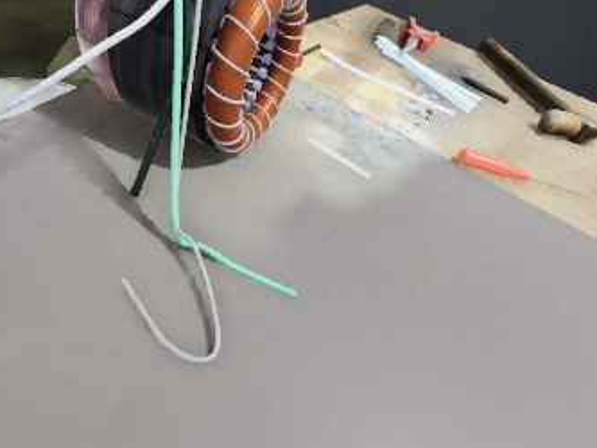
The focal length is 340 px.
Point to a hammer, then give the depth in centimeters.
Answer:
(576, 124), 39.9 centimeters

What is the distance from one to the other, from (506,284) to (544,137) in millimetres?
294

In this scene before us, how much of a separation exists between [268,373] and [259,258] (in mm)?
55

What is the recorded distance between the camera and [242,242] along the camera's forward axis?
18.1 centimetres

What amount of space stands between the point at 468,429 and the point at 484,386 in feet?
0.08

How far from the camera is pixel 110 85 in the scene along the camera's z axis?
0.606 feet

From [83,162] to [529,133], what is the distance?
460 mm

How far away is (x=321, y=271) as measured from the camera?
0.601 feet

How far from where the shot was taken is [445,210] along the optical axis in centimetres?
25.1

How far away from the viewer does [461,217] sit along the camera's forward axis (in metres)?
0.25

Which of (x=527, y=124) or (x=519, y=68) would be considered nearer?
(x=527, y=124)

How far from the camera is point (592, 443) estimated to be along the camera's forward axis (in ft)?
0.54

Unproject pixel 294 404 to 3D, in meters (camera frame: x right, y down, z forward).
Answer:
(-0.002, 0.068, 0.138)

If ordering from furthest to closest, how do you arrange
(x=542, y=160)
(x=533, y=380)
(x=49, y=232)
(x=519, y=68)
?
(x=519, y=68)
(x=542, y=160)
(x=533, y=380)
(x=49, y=232)

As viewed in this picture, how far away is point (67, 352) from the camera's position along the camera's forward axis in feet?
0.42

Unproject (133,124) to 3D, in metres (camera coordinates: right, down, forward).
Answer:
(-0.109, -0.067, 0.217)

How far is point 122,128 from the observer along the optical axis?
212 mm
